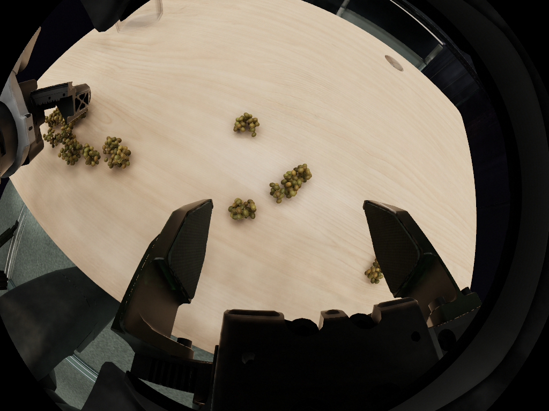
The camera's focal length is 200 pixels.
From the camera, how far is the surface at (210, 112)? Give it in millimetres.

Somewhere near 166 mm.

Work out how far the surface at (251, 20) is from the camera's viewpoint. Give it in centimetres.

22.4 cm.

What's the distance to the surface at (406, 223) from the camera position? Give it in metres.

0.069 m from the camera.

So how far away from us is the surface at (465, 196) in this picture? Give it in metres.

0.241 m, roughly.

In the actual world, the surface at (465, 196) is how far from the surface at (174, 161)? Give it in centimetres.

Roughly 42.1 cm.

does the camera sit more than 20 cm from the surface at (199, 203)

nope

